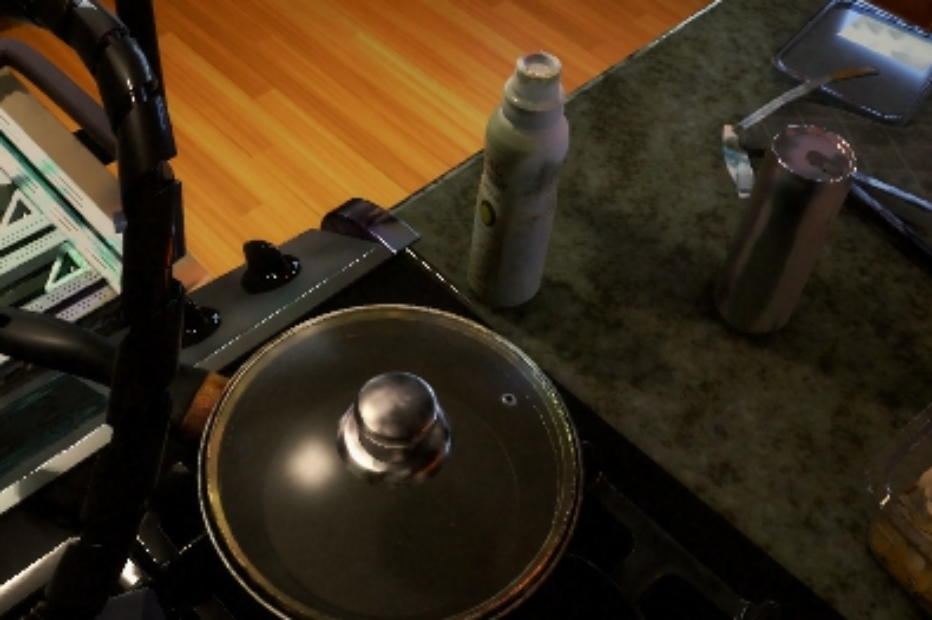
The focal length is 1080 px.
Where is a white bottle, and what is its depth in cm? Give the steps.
Location: (541, 152)
Edge pixels: (483, 174), (556, 183)
Apparent span = sqrt((556 - 483)^2 + (183 - 174)^2) = 74 px
Actual span ≈ 4.8 cm
Depth = focal length * actual span / apparent span = 1080 * 4.8 / 74 = 70.1 cm
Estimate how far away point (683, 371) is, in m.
0.740
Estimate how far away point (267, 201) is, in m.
2.078
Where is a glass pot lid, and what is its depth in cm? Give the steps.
Location: (378, 470)
Edge pixels: (205, 472), (575, 472)
Apparent span = 575 - 205 = 370 px
Actual span ≈ 18.9 cm
Depth = focal length * actual span / apparent span = 1080 * 18.9 / 370 = 55.2 cm
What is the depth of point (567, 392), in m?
0.723
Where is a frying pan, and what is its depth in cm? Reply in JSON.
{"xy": [199, 399], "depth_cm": 59.1}
